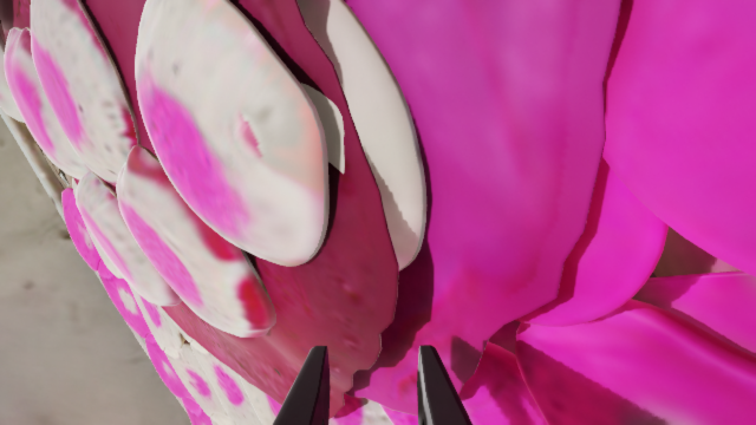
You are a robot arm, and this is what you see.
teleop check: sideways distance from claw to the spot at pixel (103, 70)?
90 mm left
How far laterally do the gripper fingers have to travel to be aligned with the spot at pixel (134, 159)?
77 mm left
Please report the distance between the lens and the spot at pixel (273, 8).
118 mm
